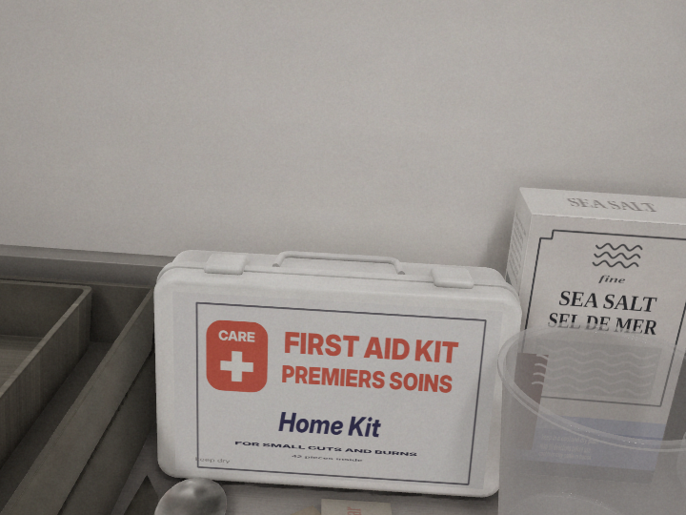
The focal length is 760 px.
Answer this for the image: the surface at (375, 213) closer to the camera than the clear cup seen at (612, 512)? Return a boolean.
False

For this image, determine the depth of the surface at (486, 240). Use m.
0.490 meters

What distance separates the surface at (21, 193) from the camera? Use m.
0.498 meters

The surface at (323, 185) further away than the surface at (472, 281)? Return a boolean.
True

